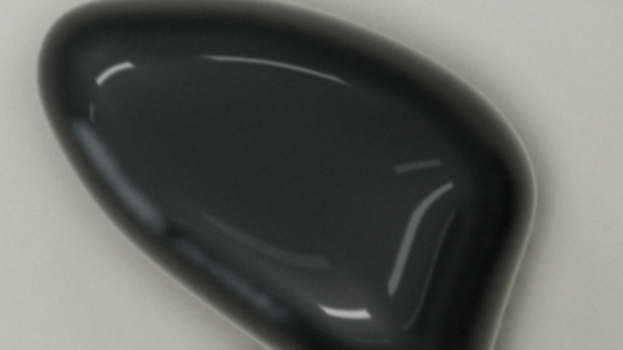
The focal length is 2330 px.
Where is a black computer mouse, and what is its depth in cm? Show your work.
Position in the image: (303, 166)
Opposite edges: (39, 96), (523, 254)
Size in the image = √((523 - 39)² + (254 - 96)²) = 509 px
Actual size ≈ 8.9 cm
Distance from the camera = focal length · actual size / size in the image = 2330 · 8.9 / 509 = 40.7 cm
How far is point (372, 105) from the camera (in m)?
0.398
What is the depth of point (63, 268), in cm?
43.2
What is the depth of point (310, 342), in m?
0.391
